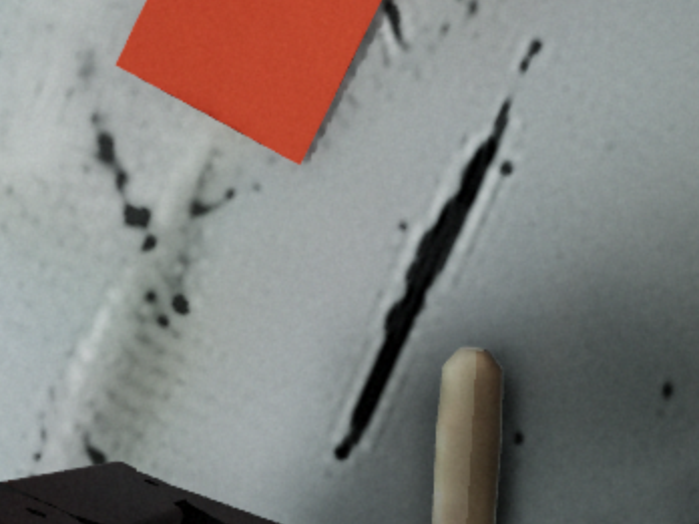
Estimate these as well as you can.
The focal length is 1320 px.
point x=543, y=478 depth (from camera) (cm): 21.9
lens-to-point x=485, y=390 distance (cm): 21.2
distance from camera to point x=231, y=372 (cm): 22.8
